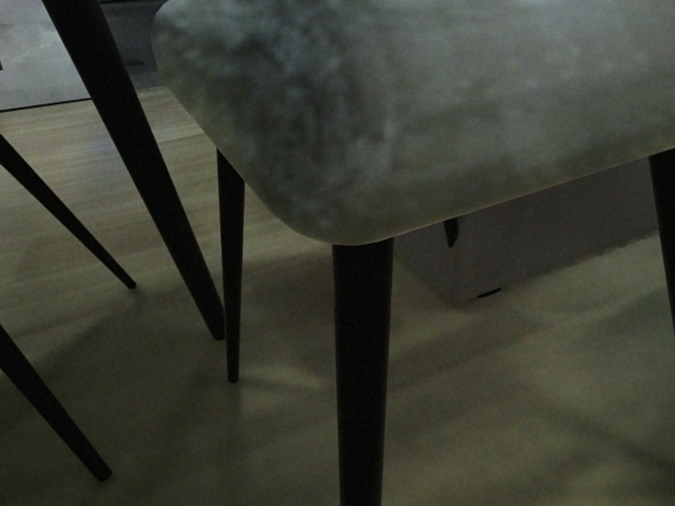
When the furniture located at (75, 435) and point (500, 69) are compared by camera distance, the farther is the furniture located at (75, 435).
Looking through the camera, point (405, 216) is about 5.0 in away.
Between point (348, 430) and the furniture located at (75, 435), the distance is 15.6 in.
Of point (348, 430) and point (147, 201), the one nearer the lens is point (348, 430).
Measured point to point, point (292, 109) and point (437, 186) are 1.8 in apart.
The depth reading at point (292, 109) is 4.2 in.
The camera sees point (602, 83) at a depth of 5.2 in.
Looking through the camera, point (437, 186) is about 4.9 in away.
